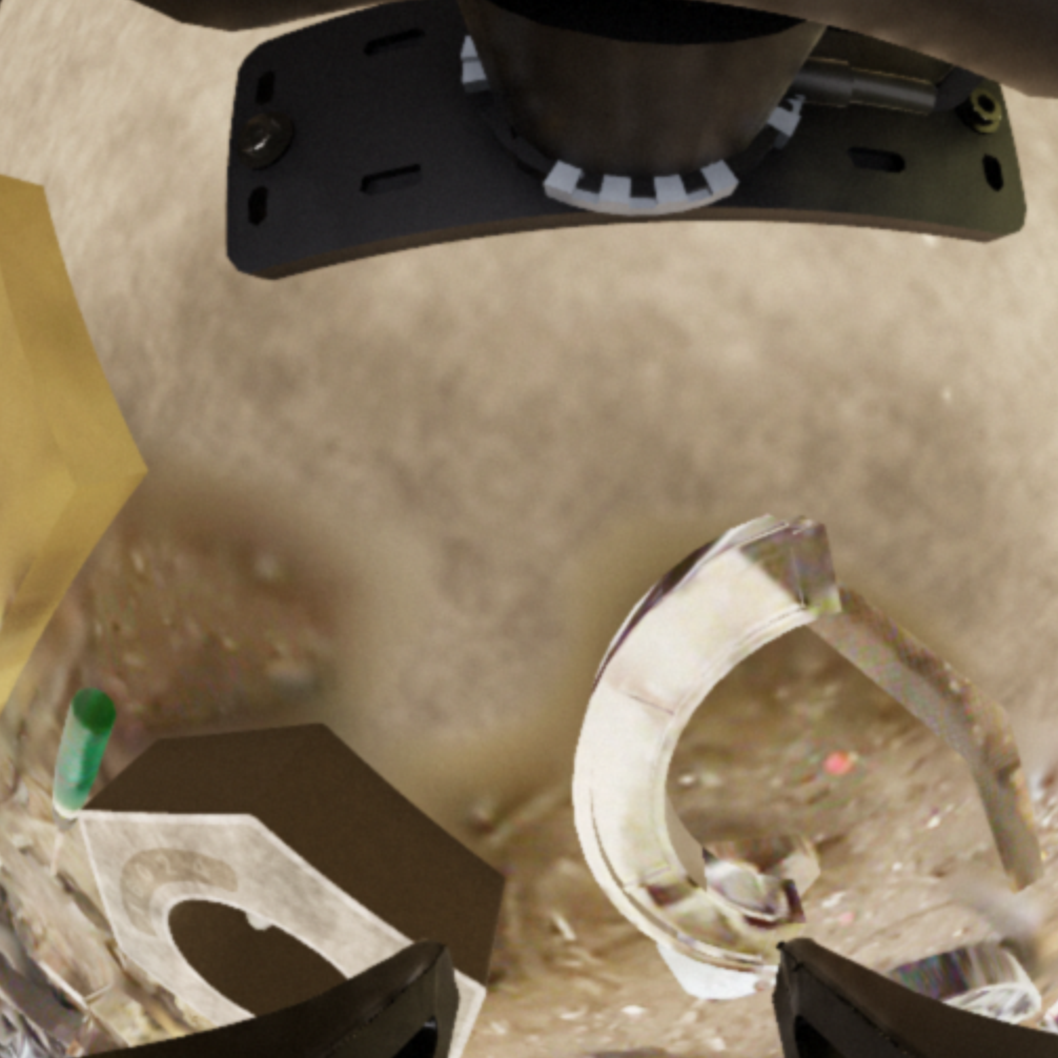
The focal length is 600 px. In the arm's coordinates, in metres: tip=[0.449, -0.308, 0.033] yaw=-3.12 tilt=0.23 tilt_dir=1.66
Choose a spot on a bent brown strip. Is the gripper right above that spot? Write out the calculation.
Bent brown strip: pixel (1014, 823)
Spot straight below the gripper: (610, 778)
Gap right in the image ≈ 0.144 m
Gap up in the image ≈ -0.050 m
Image right, in the arm's axes = (cos(yaw), sin(yaw)) = (cos(-3.12), sin(-3.12)) = (-1.000, -0.022)
Image up, in the arm's axes = (-sin(yaw), cos(yaw)) = (0.022, -1.000)
Move = gap right × image right + gap up × image up = 0.144 × (-1.000, -0.022) + (-0.050) × (0.022, -1.000) = (-0.145, 0.047) m
Target = tip + move = (0.449, -0.308) + (-0.145, 0.047) = (0.304, -0.261) m
Distance to move = √((-0.145)² + 0.047²) = 0.152 m
Lined up (within 0.02 m)? 0.152 ≥ 0.02, so no
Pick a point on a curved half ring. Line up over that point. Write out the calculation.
Curved half ring: pixel (625, 745)
Spot straight below the gripper: (610, 778)
Gap right in the image ≈ 0.003 m
Gap up in the image ≈ 0.009 m
Image right, in the arm's axes = (cos(yaw), sin(yaw)) = (cos(-3.12), sin(-3.12)) = (-1.000, -0.022)
Image up, in the arm's axes = (-sin(yaw), cos(yaw)) = (0.022, -1.000)
Move = gap right × image right + gap up × image up = 0.003 × (-1.000, -0.022) + 0.009 × (0.022, -1.000) = (-0.003, -0.009) m
Target = tip + move = (0.449, -0.308) + (-0.003, -0.009) = (0.446, -0.317) m
Distance to move = √((-0.003)² + (-0.009)²) = 0.009 m
Lined up before moving (within 0.02 m)? 0.009 < 0.02, so yes
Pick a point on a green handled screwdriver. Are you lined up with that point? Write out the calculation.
Green handled screwdriver: pixel (95, 711)
Spot straight below the gripper: (610, 778)
Gap right in the image ≈ -0.174 m
Gap up in the image ≈ -0.002 m
Image right, in the arm's axes = (cos(yaw), sin(yaw)) = (cos(-3.12), sin(-3.12)) = (-1.000, -0.022)
Image up, in the arm's axes = (-sin(yaw), cos(yaw)) = (0.022, -1.000)
Move = gap right × image right + gap up × image up = -0.174 × (-1.000, -0.022) + (-0.002) × (0.022, -1.000) = (0.174, 0.006) m
Target = tip + move = (0.449, -0.308) + (0.174, 0.006) = (0.623, -0.302) m
Distance to move = √(0.174² + 0.006²) = 0.174 m
Lined up (within 0.02 m)? 0.174 ≥ 0.02, so no
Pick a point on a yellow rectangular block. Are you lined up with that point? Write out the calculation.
Yellow rectangular block: pixel (22, 436)
Spot straight below the gripper: (610, 778)
Gap right in the image ≈ -0.157 m
Gap up in the image ≈ 0.089 m
Image right, in the arm's axes = (cos(yaw), sin(yaw)) = (cos(-3.12), sin(-3.12)) = (-1.000, -0.022)
Image up, in the arm's axes = (-sin(yaw), cos(yaw)) = (0.022, -1.000)
Move = gap right × image right + gap up × image up = -0.157 × (-1.000, -0.022) + 0.089 × (0.022, -1.000) = (0.159, -0.086) m
Target = tip + move = (0.449, -0.308) + (0.159, -0.086) = (0.608, -0.394) m
Distance to move = √(0.159² + (-0.086)²) = 0.181 m
Lined up (within 0.02 m)? 0.181 ≥ 0.02, so no
